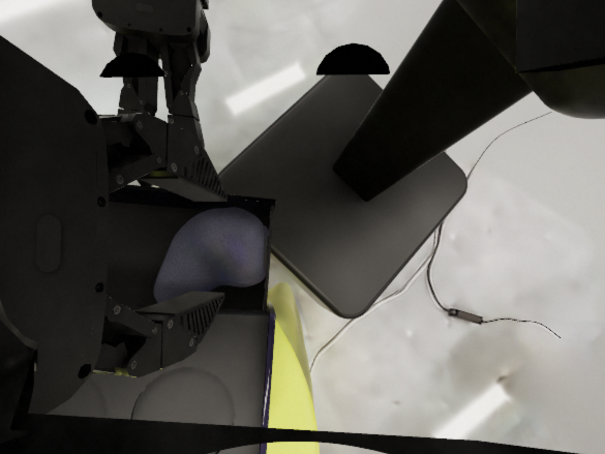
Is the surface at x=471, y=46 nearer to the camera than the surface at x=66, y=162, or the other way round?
the surface at x=66, y=162
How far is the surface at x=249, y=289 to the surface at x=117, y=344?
about 7.6 inches
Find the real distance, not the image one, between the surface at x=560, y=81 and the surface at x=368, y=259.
about 24.2 inches
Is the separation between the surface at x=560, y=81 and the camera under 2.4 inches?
no
